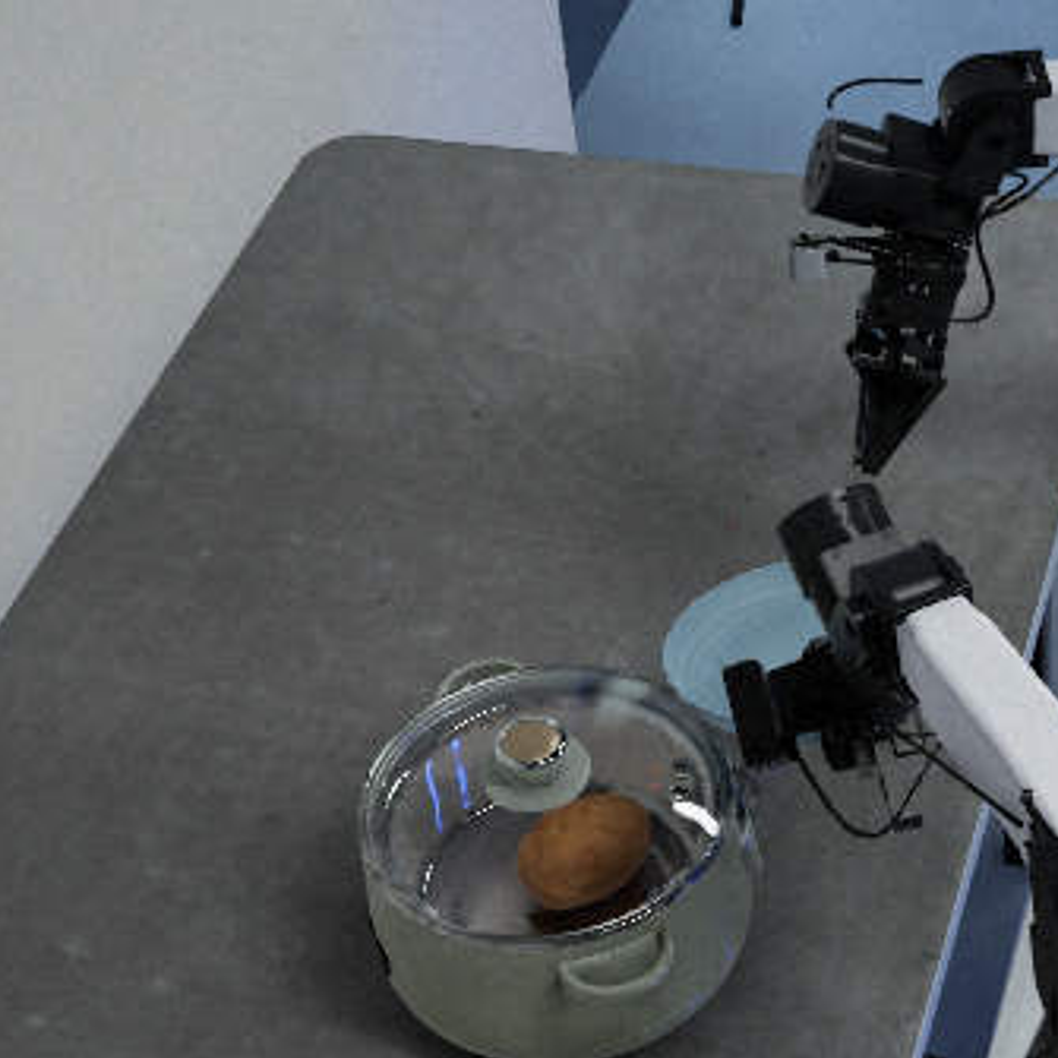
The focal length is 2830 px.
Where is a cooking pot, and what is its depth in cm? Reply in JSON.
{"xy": [437, 977], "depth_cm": 175.1}
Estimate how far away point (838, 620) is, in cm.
151.5
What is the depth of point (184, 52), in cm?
232.7
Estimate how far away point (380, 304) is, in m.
2.407
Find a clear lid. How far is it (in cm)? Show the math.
Pixel: (516, 838)
Opposite edges: (360, 803), (729, 803)
Apparent size = 729 - 360 = 369 px
True size ≈ 23.4 cm
Distance = focal length * true size / apparent size = 2830 * 23.4 / 369 = 179.5 cm
